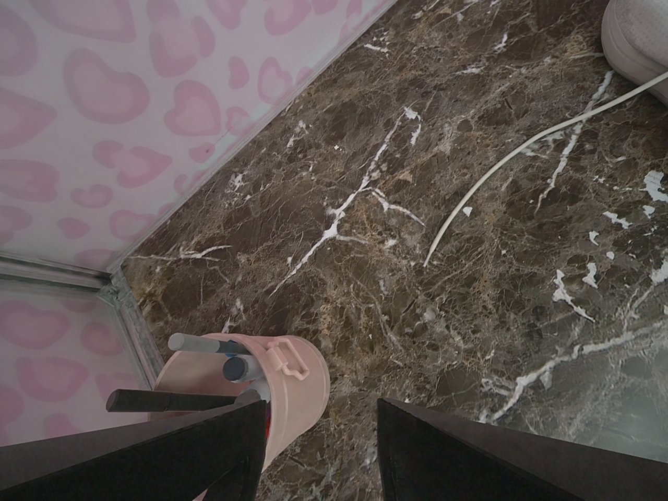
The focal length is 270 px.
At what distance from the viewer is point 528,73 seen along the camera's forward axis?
0.29 m

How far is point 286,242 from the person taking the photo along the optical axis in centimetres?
31.5

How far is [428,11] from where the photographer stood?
0.36 meters

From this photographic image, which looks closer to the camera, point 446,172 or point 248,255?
point 446,172

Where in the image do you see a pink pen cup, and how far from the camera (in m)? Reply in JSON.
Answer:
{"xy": [302, 384], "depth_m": 0.197}

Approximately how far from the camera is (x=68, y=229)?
351mm

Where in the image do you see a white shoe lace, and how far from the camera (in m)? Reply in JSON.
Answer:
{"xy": [621, 98], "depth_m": 0.232}

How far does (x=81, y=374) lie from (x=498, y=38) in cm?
64.3

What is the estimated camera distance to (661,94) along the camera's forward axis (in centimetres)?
24.2

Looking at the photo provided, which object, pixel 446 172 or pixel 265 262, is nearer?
pixel 446 172

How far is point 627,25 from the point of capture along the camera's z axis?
9.89 inches

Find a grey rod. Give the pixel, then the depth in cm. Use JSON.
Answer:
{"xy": [197, 344], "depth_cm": 12.0}

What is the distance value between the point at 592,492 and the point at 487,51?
425 millimetres

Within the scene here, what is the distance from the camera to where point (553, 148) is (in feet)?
0.86

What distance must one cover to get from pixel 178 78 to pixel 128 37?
0.05 m

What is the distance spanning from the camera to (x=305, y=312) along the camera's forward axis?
11.12 inches

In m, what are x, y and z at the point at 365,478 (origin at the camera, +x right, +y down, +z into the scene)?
(0.027, 0.193, 0.224)

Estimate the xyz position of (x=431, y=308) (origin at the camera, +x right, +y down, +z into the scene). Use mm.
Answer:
(91, 55, 249)

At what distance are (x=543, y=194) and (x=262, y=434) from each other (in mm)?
301
